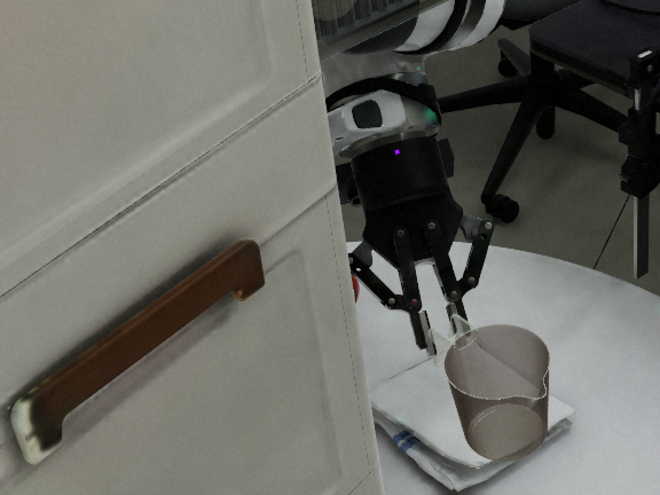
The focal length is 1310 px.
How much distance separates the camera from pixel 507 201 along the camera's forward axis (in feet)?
9.157

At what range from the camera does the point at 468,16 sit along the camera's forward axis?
3.334 ft

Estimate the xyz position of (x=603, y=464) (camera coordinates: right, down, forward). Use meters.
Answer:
(0.251, 0.200, 1.211)

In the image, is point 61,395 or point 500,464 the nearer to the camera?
point 61,395

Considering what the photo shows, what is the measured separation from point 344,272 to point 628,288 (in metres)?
0.780

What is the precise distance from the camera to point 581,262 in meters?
2.670

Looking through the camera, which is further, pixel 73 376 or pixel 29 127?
pixel 73 376

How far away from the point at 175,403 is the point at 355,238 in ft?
7.302

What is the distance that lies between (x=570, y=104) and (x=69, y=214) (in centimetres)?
247.7

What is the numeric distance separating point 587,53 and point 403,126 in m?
0.400

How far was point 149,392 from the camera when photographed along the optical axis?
60.8 cm

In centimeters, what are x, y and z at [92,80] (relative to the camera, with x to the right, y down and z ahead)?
(-9.6, -6.7, 52.5)

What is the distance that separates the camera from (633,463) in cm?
120.7

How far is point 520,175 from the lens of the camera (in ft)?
9.698

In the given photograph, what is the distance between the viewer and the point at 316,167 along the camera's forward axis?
65.3 cm

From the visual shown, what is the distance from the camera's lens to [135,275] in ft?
1.884

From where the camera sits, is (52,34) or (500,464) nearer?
(52,34)

